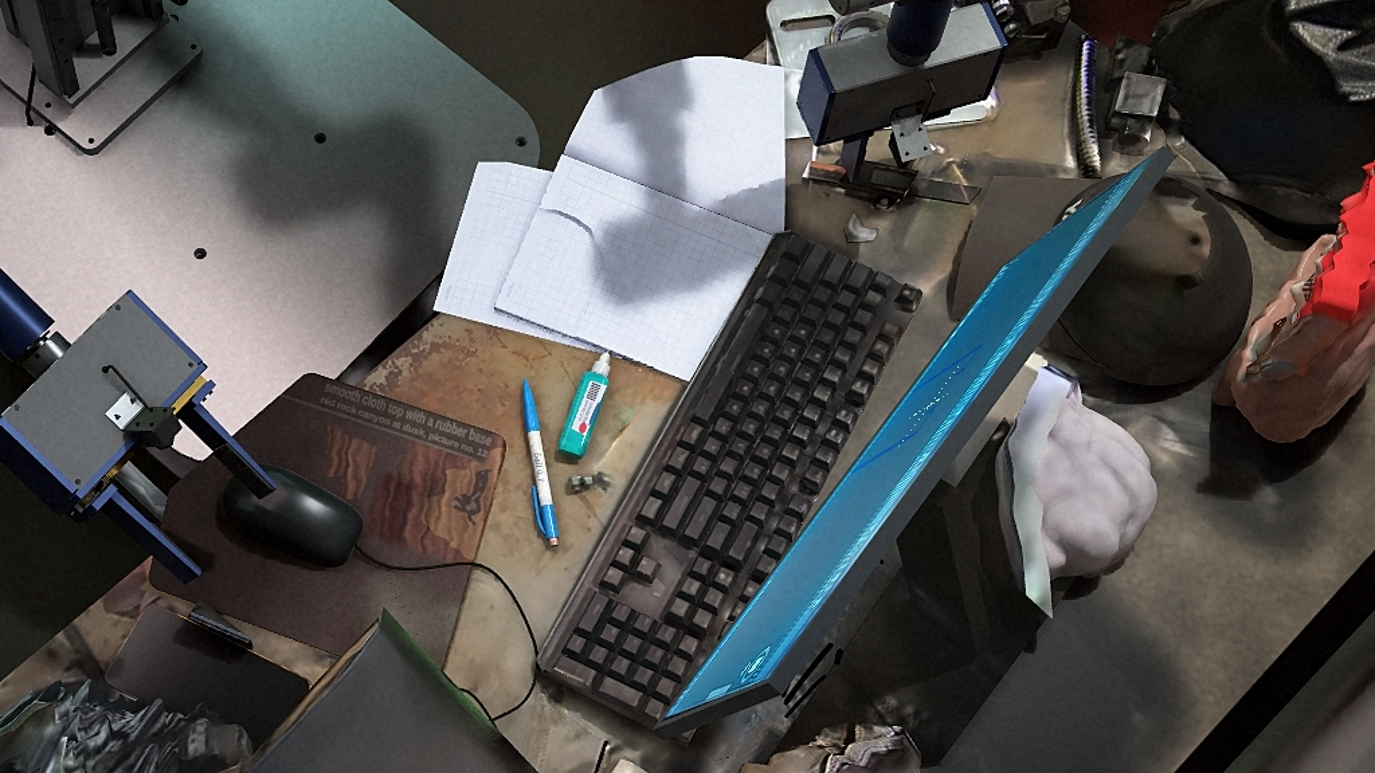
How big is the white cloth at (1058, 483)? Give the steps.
Physical span ≈ 13.2 cm
Opposite edges: (1003, 537), (1119, 425)
Apparent span = √((1119 - 1003)² + (537 - 425)²) = 161 px
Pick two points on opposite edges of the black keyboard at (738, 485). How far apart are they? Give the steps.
Physical span ≈ 13.8 cm
Opposite edges: (658, 440), (804, 522)
Apparent span = √((804 - 658)² + (522 - 440)²) = 167 px
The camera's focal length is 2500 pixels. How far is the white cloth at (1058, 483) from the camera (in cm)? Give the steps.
Depth = focal length × physical span / apparent span = 2500 × 13.2 / 161 = 205.0 cm
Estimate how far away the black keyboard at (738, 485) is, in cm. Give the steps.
Depth = focal length × physical span / apparent span = 2500 × 13.8 / 167 = 206.6 cm
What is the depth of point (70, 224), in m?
2.51
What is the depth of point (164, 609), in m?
1.94
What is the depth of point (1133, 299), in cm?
202.4
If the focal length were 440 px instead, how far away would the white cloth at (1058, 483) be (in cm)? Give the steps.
Depth = focal length × physical span / apparent span = 440 × 13.2 / 161 = 36.1 cm
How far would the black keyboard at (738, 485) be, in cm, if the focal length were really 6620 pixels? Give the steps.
Depth = focal length × physical span / apparent span = 6620 × 13.8 / 167 = 547.0 cm
